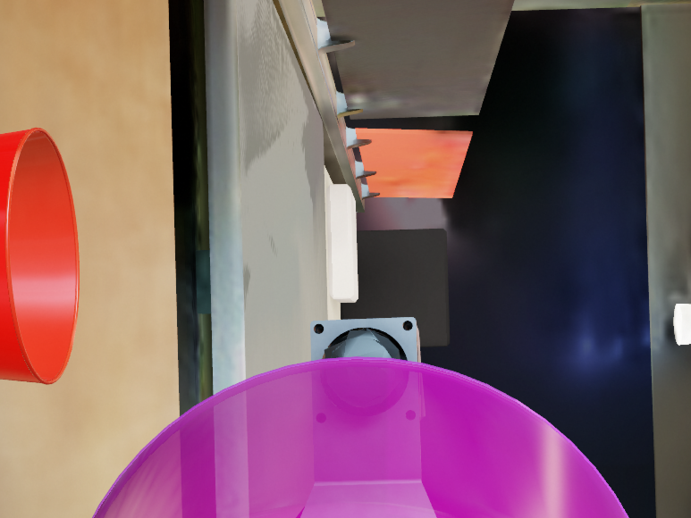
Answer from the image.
The distance between the lens and the point at (18, 20) is 67cm.
Measured point to point, the point at (169, 203) and the point at (135, 157) are 13cm apart.
Taking depth into account, the point at (156, 182) and the point at (18, 20) are 37cm apart.
